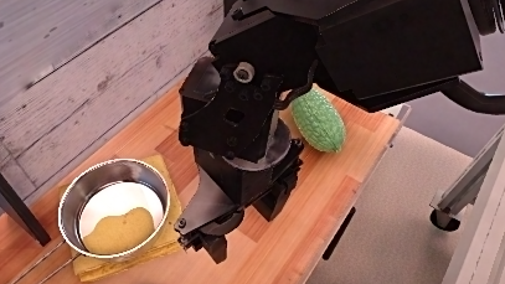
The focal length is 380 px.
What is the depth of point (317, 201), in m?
0.37
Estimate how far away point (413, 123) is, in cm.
108.3
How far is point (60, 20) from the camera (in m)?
0.30
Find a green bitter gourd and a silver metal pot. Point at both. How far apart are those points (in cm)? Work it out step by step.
Green bitter gourd: at (328, 128), depth ≈ 37.2 cm
Silver metal pot: at (96, 195), depth ≈ 37.2 cm
Gap in the image plane ≈ 23.8 cm
Depth gap = 37.2 − 37.2 = 0.0 cm
Straight-line distance = √(gap in the image plane² + depth gap²) = √(23.8² + 0.0²) = 23.8 cm
